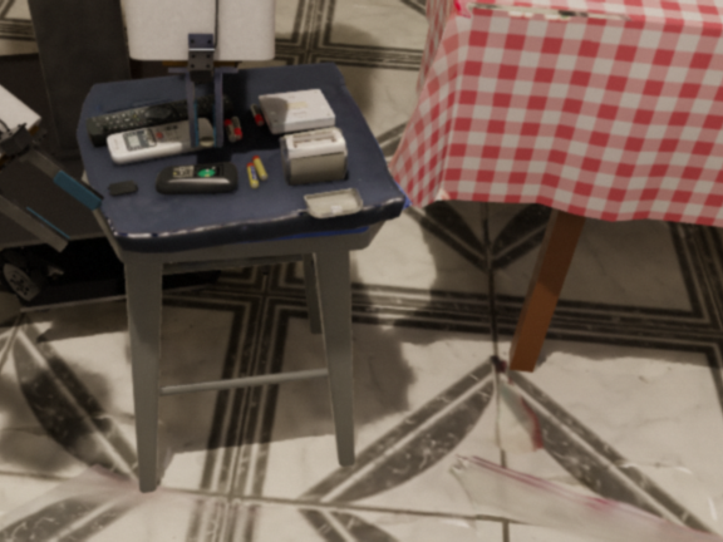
Operator: Can you tell if the black remote control seen at 119,124 is more than 700 mm away from the camera? Write 1 for yes and 0 for no.
Robot: 1
Operator: Can you tell if the white remote control seen at 173,134 is more than 2000 mm away from the camera? Write 1 for yes and 0 for no.
Robot: 0
Operator: Can you tell if the spot at pixel 565,236 is more than 1000 mm away from the camera? Write 1 for yes and 0 for no.
Robot: 1
Operator: Can you tell if the black glucose meter seen at 224,178 is more than 500 mm away from the camera? Write 1 for yes and 0 for no.
Robot: 1
Operator: Can you tell if the clear plastic lid seen at 328,205 is more than 400 mm away from the camera? Write 1 for yes and 0 for no.
Robot: 1
Operator: Can you tell if the white square box seen at 290,111 is more than 1800 mm away from the camera? Write 1 for yes and 0 for no.
Robot: 0
Operator: The spot at pixel 65,195 is further than the spot at pixel 143,345 by how much? Measure in mm.
Robot: around 279 mm
